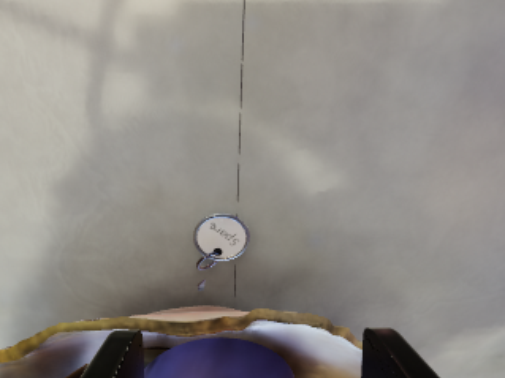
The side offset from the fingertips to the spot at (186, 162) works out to one inch to the left.
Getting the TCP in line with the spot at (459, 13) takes three inches to the right and four inches up.
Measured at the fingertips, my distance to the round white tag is three inches.
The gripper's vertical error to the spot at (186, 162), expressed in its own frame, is two inches up.
